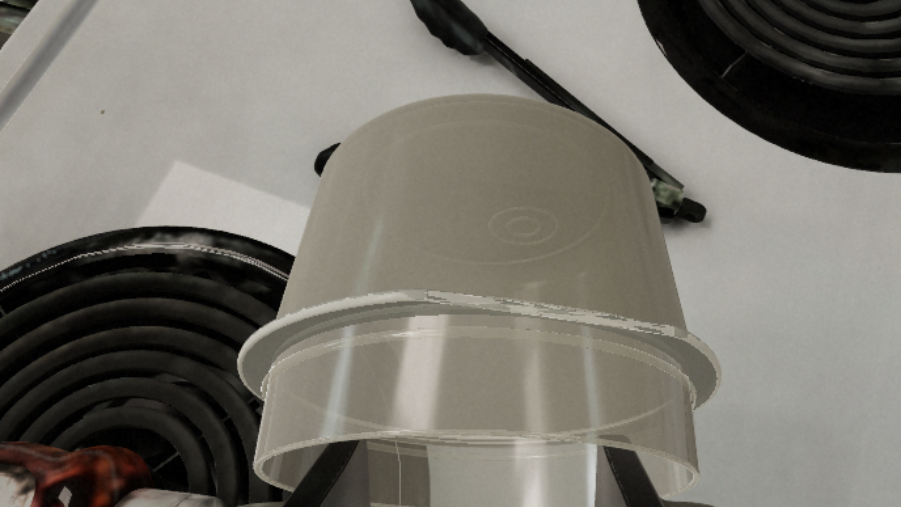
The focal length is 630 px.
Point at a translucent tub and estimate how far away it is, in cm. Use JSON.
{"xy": [474, 363], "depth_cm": 9.1}
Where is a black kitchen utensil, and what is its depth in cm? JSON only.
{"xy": [455, 18], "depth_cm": 30.2}
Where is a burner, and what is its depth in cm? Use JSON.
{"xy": [18, 387], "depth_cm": 26.2}
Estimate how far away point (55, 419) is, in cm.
25.9
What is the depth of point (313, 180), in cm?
30.4
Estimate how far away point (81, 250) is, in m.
0.286
